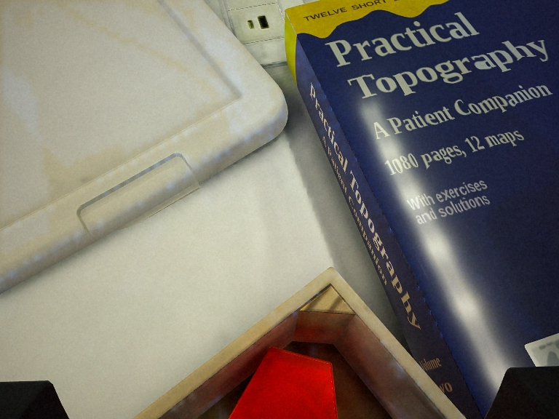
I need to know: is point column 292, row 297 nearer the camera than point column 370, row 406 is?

yes

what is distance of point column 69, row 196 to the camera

20.5 centimeters

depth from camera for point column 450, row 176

17.2 centimeters

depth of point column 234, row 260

20.2 centimeters

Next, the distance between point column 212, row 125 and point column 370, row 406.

16.1 centimeters

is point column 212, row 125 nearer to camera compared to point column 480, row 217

no

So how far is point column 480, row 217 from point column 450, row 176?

2.2 centimeters

